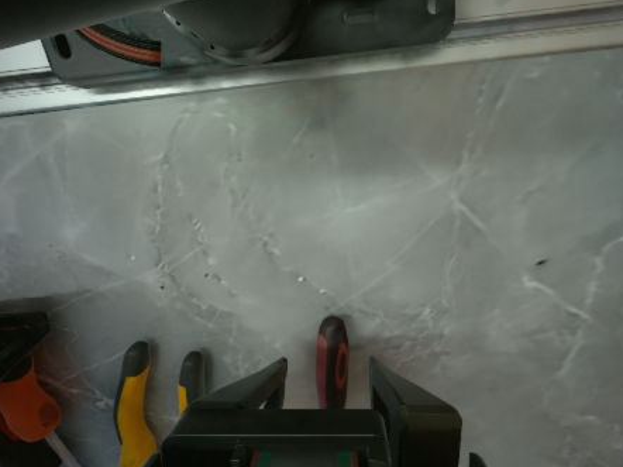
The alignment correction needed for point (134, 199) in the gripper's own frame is 0.11 meters to the left and 0.10 meters up.
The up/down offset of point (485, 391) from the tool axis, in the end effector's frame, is 0.04 meters down.
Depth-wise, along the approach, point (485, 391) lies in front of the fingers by 0.03 meters.
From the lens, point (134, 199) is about 0.17 meters away.
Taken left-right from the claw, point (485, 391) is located 0.12 meters to the right.
